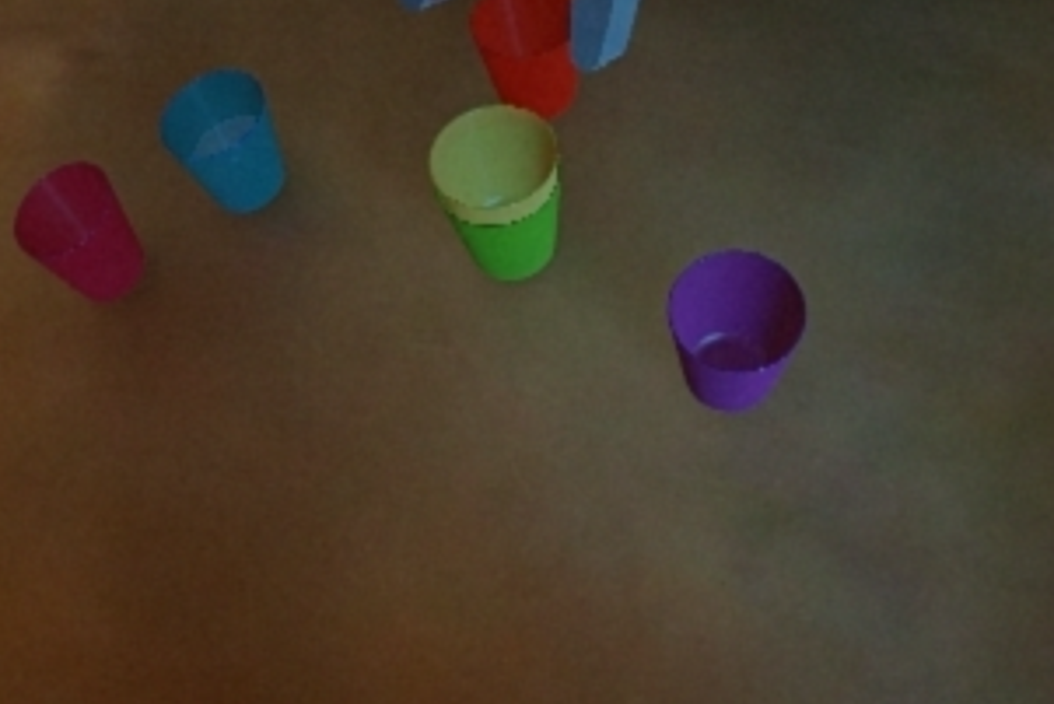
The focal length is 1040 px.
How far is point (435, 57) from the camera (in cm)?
77.4
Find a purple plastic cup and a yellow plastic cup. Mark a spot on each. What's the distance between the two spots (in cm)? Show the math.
Purple plastic cup: at (733, 362), depth ≈ 65.3 cm
Yellow plastic cup: at (484, 166), depth ≈ 65.9 cm
Gap across the image ≈ 20.4 cm
Depth gap = 65.9 - 65.3 = 0.6 cm
Distance = √(gap across the image² + depth gap²) = √(20.4² + 0.6²) = 20.4 cm
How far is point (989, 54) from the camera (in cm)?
77.0
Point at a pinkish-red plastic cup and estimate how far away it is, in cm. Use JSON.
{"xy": [82, 197], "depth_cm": 66.3}
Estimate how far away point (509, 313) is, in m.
0.673
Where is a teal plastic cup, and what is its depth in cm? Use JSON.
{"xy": [236, 173], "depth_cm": 65.9}
